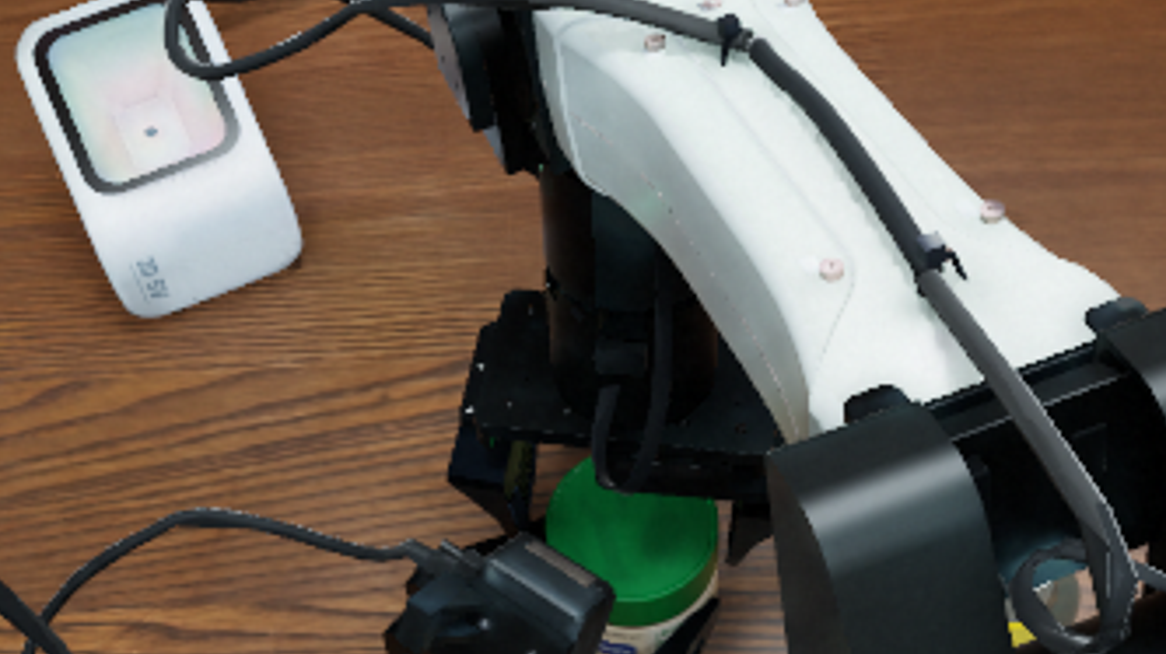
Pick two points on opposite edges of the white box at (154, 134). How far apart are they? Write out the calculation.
Physical size ≈ 13.9 cm
Edge pixels: (96, 0), (222, 292)
Size in the image = √((222 - 96)² + (292 - 0)²) = 318 px
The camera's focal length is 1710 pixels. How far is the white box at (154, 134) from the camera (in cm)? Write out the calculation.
Distance = focal length × physical size / size in the image = 1710 × 13.9 / 318 = 74.7 cm
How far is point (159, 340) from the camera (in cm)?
80.1
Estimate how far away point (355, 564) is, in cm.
74.8
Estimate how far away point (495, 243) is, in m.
0.819
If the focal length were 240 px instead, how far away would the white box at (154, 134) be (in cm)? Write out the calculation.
Distance = focal length × physical size / size in the image = 240 × 13.9 / 318 = 10.5 cm
